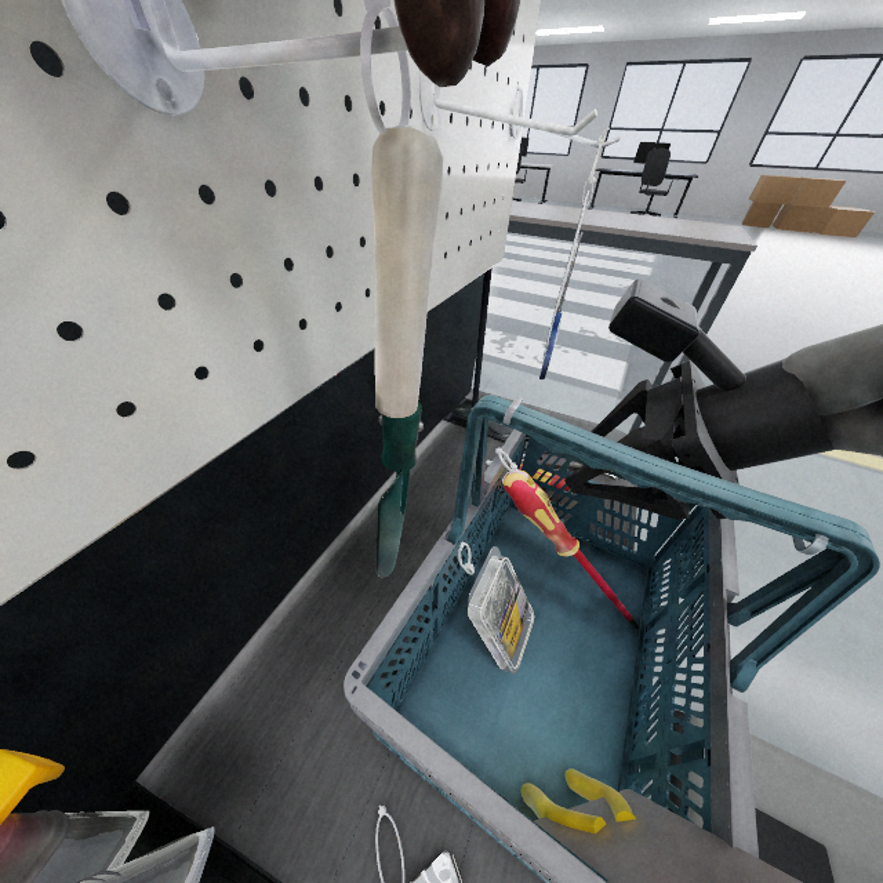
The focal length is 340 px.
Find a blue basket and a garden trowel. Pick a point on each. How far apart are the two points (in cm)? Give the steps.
Blue basket: at (600, 668), depth ≈ 32.7 cm
Garden trowel: at (395, 229), depth ≈ 9.8 cm
Gap in the image plane ≈ 32.6 cm
Depth gap = 32.7 - 9.8 = 22.9 cm
Distance = √(gap in the image plane² + depth gap²) = √(32.6² + 22.9²) = 39.8 cm
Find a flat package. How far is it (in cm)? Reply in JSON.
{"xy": [552, 333], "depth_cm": 43.4}
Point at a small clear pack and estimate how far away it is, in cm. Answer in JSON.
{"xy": [494, 606], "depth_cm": 29.2}
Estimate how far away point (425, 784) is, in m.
0.267
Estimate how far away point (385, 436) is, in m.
0.152
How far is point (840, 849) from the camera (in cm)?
58.8
